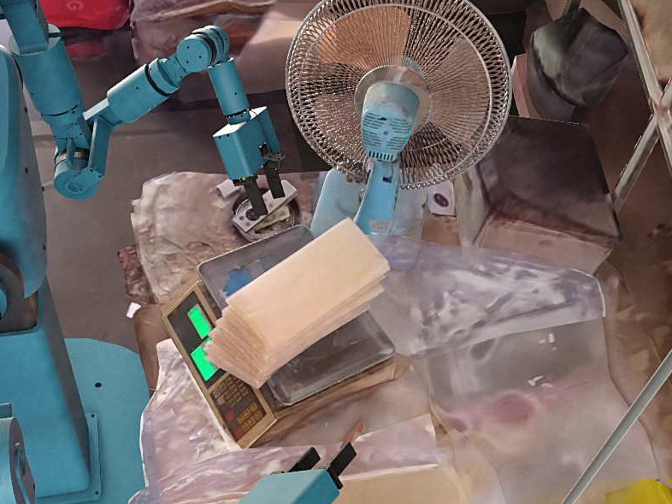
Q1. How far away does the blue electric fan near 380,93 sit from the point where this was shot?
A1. 1.63 m.

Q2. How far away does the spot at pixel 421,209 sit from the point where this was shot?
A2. 1.95 m.

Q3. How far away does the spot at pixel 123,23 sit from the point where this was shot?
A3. 2.79 m.

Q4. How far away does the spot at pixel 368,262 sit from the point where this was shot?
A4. 1.55 m.

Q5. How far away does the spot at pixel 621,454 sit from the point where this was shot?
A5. 1.64 m.

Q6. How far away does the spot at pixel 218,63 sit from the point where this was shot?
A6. 1.61 m.

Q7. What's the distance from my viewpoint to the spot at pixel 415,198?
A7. 1.95 m.

